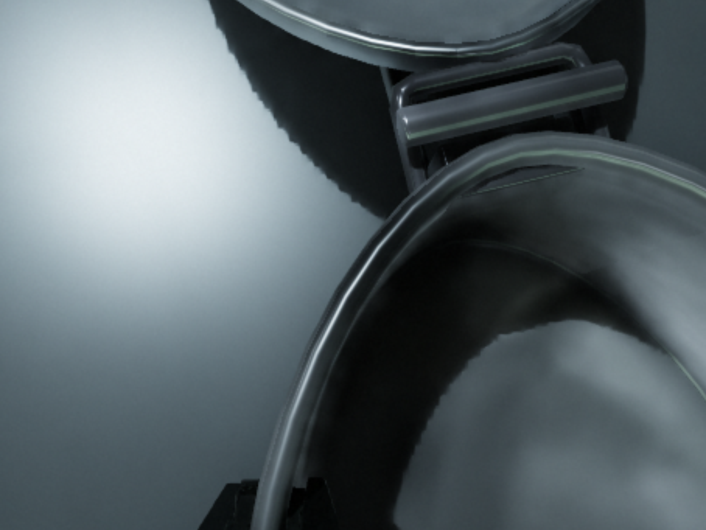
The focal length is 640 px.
The real-world distance between the spot at (608, 269) and the spot at (268, 142) is approximately 8.5 centimeters.
The camera depth at the spot at (608, 269) is 13.9 centimeters.
Seen from the camera, the spot at (280, 69) lies at a depth of 16.1 centimeters.
The spot at (484, 505) lies at roughly 14.3 centimeters from the camera.
Between the spot at (484, 505) and the spot at (3, 314), the distance is 12.0 centimeters.
In the real scene, the spot at (280, 69) and the spot at (128, 418) are separated by 9.3 centimeters, point to point.
